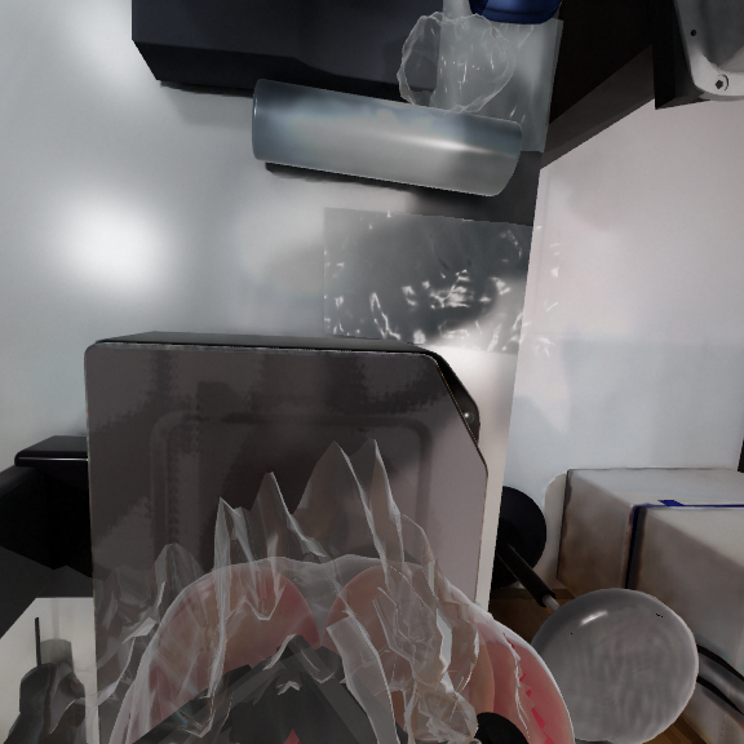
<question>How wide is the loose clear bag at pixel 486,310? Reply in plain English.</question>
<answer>Something like 13.5 centimetres.</answer>
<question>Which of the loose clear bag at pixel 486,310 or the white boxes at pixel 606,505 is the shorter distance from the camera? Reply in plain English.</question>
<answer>Pretty sure it's the loose clear bag.</answer>
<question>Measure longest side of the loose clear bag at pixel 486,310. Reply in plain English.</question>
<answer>Around 26.1 centimetres long.</answer>
